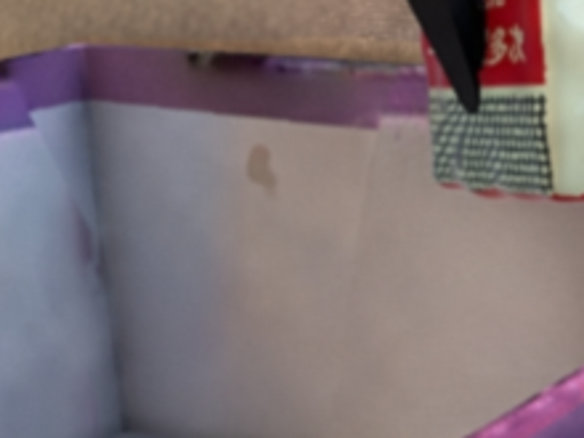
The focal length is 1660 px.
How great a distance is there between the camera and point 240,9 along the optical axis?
18.02 inches

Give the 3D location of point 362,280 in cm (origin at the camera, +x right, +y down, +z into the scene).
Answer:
(1.8, 1.6, 42.9)

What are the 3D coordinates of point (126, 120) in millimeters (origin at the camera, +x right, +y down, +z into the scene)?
(-46, -27, 461)

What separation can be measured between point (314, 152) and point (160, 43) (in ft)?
0.223

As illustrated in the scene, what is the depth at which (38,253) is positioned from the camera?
0.455 metres

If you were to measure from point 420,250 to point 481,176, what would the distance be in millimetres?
122

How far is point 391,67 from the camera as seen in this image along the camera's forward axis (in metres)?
0.411

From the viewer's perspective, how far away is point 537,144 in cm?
27.0

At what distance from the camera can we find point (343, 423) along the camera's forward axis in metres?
0.443

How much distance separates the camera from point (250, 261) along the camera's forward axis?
44.8cm

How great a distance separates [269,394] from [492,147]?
7.18 inches

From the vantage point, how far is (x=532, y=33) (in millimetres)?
268

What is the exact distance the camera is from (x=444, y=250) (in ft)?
1.356

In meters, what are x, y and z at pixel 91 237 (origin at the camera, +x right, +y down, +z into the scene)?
(-0.057, 0.005, 0.471)

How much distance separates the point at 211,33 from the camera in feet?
1.510
